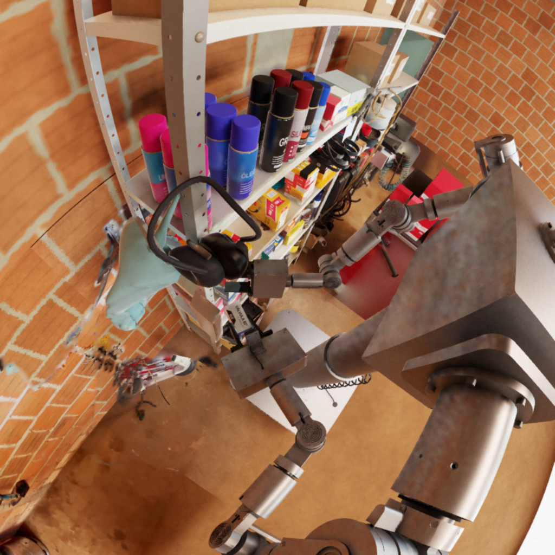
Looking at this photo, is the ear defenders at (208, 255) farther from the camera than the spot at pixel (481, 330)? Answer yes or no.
yes
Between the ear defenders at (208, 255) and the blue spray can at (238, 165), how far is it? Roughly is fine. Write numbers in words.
seven inches
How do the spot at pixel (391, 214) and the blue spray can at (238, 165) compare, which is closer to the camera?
the blue spray can at (238, 165)
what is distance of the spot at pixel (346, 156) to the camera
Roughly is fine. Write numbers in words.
thirty-nine inches
